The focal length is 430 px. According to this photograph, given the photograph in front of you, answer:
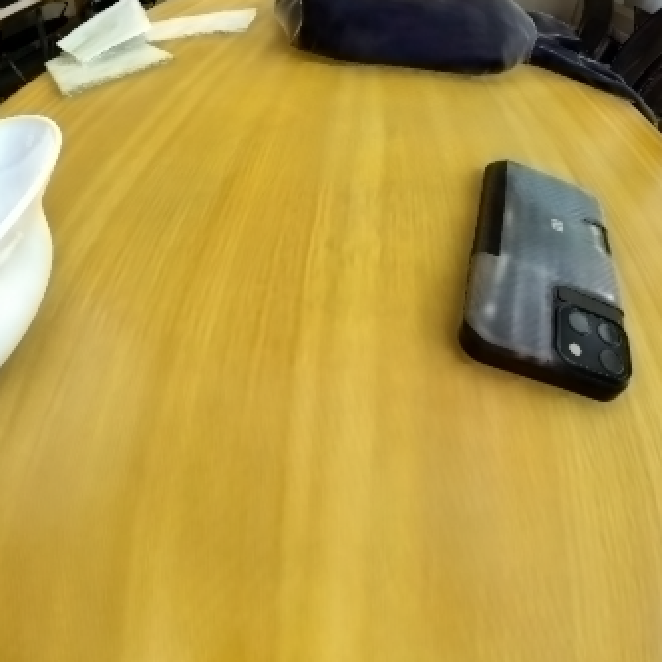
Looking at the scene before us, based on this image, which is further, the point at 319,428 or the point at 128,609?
the point at 319,428

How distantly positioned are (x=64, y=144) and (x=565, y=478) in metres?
0.357

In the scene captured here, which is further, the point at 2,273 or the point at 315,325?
the point at 315,325

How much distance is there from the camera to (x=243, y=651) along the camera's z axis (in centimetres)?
9.2

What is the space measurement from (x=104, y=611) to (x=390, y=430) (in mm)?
107

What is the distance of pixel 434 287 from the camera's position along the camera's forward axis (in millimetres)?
175

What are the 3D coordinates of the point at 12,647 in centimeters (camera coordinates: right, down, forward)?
(-10.5, 9.0, 8.3)

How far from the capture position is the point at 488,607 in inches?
3.92

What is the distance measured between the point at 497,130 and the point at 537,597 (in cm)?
30.3

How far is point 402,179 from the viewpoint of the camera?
0.225 metres

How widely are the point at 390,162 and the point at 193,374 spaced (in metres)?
0.165

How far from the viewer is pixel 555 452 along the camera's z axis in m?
0.131

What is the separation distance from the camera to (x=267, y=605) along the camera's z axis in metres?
0.100

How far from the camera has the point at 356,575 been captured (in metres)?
0.106

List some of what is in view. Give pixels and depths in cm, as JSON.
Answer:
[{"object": "paper towel", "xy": [92, 42], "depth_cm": 37.3}, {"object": "chair", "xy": [637, 48], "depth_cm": 90.5}, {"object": "navy jacket", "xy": [368, 18], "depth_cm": 32.5}, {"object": "phone", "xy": [519, 325], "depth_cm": 14.8}]

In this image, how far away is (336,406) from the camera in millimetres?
139

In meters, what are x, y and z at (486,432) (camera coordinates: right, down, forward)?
(0.052, 0.034, 0.135)

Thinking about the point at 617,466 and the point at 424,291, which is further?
the point at 424,291
